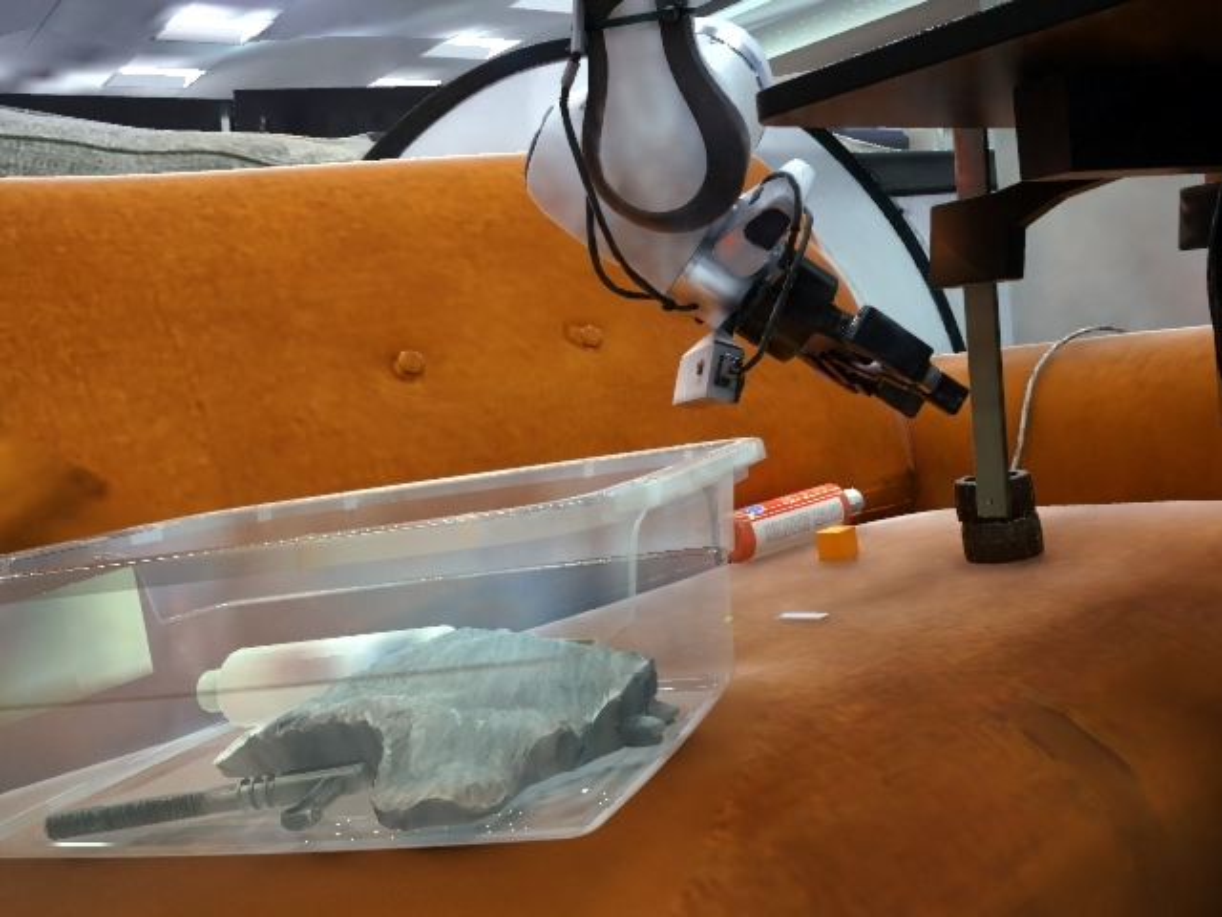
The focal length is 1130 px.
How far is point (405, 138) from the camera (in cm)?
123.1
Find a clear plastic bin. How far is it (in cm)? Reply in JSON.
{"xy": [256, 688], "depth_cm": 45.3}
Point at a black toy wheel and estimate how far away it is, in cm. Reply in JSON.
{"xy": [995, 549], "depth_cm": 85.1}
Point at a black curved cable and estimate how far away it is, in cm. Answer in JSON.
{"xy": [1211, 241], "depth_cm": 68.9}
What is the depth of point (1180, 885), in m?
0.558
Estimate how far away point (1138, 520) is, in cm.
92.8
